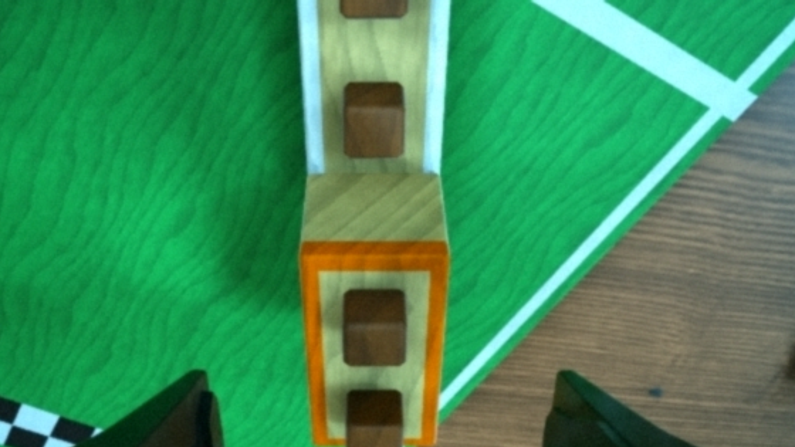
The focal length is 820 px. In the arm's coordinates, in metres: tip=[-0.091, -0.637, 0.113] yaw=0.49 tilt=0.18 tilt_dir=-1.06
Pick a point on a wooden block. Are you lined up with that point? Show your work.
Wooden block: pixel (386, 288)
Spot straight below the gripper: (378, 324)
Gap right in the image ≈ 0.003 m
Gap up in the image ≈ 0.001 m
Image right, in the arm's axes = (cos(yaw), sin(yaw)) = (cos(0.49), sin(0.49)) = (0.882, 0.471)
Image up, in the arm's axes = (-sin(yaw), cos(yaw)) = (-0.471, 0.882)
Move = gap right * image right + gap up * image up = 0.003 * (0.882, 0.471) + 0.001 * (-0.471, 0.882) = (0.002, 0.002) m
New position = tip + move = (-0.091, -0.637) + (0.002, 0.002) = (-0.089, -0.635) m
Length of the move = sqrt(0.002^2 + 0.002^2) = 0.003 m
Lined up (within 0.02 m)? 0.003 < 0.02, so yes
